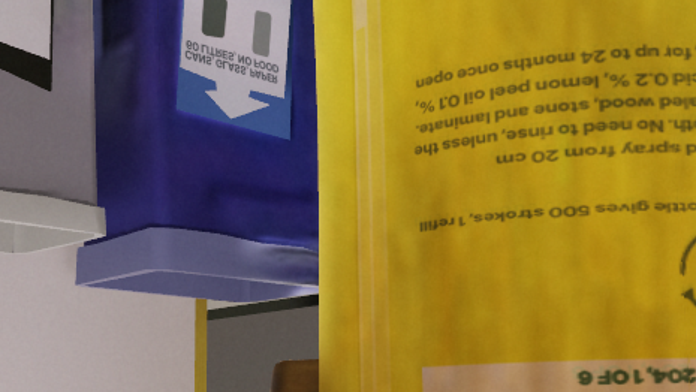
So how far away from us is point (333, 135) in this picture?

roughly 14.5 centimeters

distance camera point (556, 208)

roughly 12.2 centimeters

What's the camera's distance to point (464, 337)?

roughly 12.3 centimeters

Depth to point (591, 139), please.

roughly 12.2 centimeters

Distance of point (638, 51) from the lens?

roughly 12.4 centimeters

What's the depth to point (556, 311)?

roughly 12.0 centimeters

